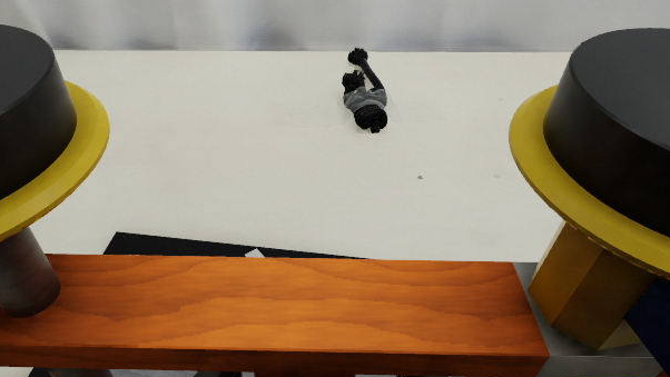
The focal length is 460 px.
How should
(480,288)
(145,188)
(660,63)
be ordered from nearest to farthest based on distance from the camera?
(660,63)
(480,288)
(145,188)

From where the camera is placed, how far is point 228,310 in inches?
3.17

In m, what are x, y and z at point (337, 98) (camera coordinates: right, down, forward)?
(0.002, -0.075, 0.391)

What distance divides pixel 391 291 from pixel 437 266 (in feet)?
0.038

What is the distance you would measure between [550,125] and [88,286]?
0.081 m

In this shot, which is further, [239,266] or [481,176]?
[481,176]

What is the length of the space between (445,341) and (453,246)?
19.8 cm

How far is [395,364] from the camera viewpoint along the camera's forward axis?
0.079m

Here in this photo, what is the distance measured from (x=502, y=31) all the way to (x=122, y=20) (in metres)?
0.363

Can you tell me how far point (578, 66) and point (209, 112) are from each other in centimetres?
33.7

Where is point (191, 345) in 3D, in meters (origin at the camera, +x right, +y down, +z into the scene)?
(-0.024, 0.026, 0.075)

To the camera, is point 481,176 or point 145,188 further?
point 481,176

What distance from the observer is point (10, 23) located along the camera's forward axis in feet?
1.403

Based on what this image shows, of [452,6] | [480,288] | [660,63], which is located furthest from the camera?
[452,6]

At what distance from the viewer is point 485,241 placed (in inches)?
10.80

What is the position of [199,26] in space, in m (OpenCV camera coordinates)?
(-0.130, -0.156, 0.439)

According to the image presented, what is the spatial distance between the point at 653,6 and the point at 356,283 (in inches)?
19.42

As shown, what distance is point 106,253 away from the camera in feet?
0.801

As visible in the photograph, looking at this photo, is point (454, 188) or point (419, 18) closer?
point (454, 188)

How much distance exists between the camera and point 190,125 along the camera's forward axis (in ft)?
1.160

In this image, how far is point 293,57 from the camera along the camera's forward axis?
44.7 cm

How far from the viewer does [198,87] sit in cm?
39.8

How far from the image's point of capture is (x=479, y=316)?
3.27 inches
